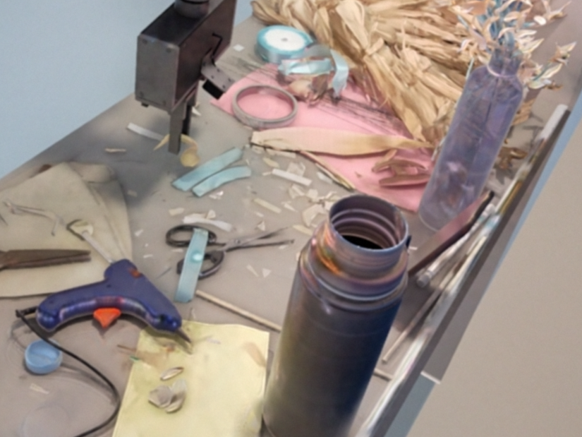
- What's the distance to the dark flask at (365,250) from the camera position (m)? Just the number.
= 0.535
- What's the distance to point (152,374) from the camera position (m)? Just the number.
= 0.729
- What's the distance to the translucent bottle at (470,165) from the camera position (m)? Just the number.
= 0.863
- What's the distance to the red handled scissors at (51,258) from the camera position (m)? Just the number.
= 0.802
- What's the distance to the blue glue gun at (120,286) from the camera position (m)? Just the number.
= 0.771
